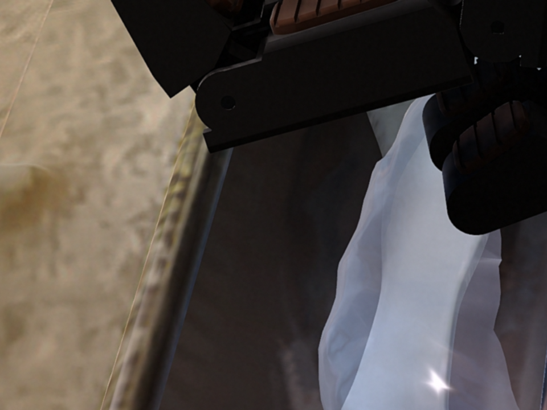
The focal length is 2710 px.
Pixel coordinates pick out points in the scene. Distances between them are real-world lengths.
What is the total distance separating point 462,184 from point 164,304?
122 millimetres

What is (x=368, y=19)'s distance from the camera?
1.453 ft

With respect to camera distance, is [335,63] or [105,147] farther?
[105,147]

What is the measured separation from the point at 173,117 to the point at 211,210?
3.3 centimetres

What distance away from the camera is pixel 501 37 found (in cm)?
44.2

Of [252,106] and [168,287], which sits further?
[168,287]

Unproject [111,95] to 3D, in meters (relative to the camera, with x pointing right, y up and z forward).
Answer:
(-0.039, 0.027, 0.655)

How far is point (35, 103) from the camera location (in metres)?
0.65

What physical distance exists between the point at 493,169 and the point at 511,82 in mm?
29

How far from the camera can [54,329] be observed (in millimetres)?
609

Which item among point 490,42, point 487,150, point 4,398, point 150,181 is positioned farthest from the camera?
point 150,181

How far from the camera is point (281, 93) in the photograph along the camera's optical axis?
448mm

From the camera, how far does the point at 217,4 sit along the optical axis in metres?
0.45

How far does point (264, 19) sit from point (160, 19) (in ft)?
0.09

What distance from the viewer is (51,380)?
23.68 inches

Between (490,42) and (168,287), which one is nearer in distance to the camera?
(490,42)

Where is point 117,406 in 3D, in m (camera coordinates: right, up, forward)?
(-0.034, -0.044, 0.592)

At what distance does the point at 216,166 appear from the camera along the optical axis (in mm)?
635

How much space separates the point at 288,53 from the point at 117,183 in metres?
0.20

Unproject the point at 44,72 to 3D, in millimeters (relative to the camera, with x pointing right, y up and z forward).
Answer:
(-56, 32, 659)

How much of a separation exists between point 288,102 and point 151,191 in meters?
0.19

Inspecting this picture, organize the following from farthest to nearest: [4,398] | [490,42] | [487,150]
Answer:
1. [4,398]
2. [487,150]
3. [490,42]

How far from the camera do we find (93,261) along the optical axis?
62.2 cm
